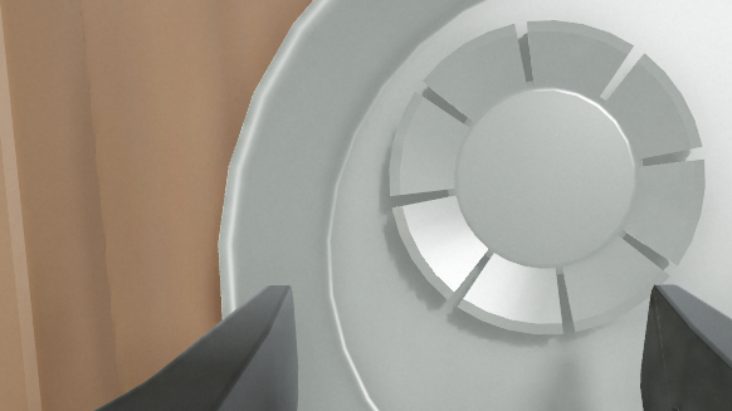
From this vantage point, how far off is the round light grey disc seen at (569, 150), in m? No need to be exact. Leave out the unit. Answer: 0.15
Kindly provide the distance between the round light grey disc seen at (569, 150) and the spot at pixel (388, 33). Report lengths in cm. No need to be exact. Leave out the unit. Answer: 3
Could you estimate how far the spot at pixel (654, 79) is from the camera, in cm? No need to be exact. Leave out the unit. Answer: 14
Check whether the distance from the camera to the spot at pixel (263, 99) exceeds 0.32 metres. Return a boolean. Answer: false
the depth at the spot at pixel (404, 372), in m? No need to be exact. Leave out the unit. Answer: 0.16
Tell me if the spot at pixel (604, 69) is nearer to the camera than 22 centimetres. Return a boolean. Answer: true
